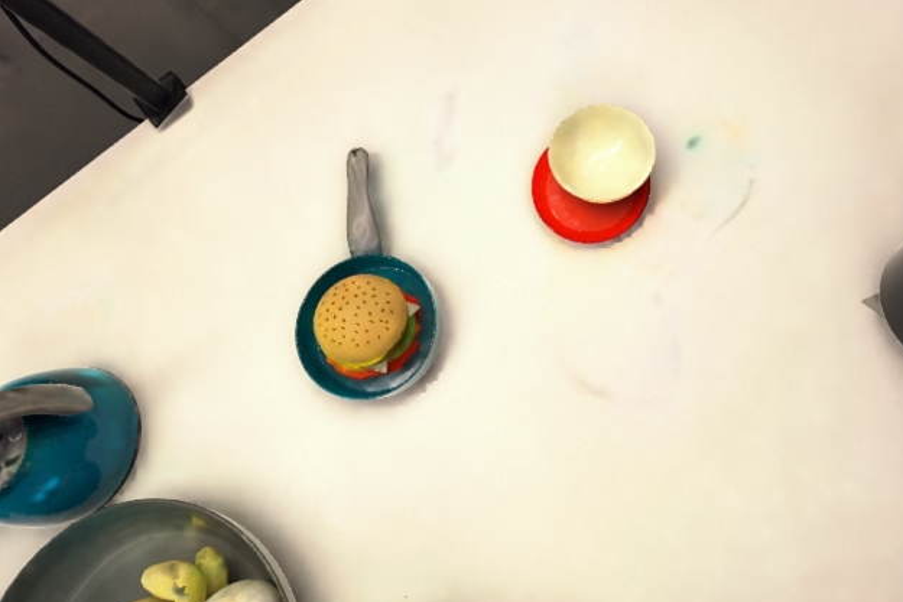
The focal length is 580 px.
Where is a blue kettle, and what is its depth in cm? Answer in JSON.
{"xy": [97, 419], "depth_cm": 44.8}
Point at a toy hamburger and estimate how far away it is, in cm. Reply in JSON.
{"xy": [383, 326], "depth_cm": 41.2}
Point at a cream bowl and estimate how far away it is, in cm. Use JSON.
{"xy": [591, 156], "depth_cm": 47.8}
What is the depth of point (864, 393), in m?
0.415
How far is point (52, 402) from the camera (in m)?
0.416
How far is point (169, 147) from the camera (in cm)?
55.1
